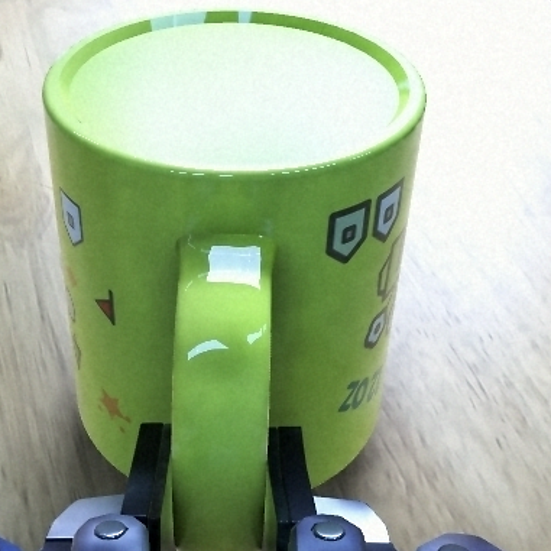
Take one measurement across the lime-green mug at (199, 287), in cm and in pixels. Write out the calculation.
Real span ~ 7.7 cm
Edges: (66, 303), (401, 264)
Apparent span = sqrt((401 - 66)**2 + (303 - 264)**2) = 337 px
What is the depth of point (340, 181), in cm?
16.1
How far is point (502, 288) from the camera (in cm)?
28.0
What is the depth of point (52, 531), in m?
0.143
